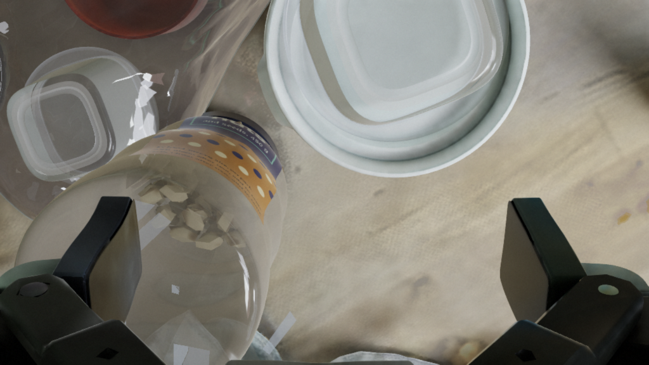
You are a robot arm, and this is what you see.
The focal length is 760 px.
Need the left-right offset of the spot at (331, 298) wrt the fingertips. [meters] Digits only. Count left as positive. -0.004
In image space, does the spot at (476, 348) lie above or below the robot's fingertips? below
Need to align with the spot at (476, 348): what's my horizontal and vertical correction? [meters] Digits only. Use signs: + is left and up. -0.091, -0.196
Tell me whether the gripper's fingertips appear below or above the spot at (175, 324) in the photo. above
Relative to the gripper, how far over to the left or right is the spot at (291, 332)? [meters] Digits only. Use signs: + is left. +0.020
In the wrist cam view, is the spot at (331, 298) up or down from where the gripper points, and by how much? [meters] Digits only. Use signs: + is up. -0.165
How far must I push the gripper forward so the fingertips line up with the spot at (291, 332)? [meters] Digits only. 0.206
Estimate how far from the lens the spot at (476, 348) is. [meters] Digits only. 0.456
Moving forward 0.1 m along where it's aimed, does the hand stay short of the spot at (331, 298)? yes
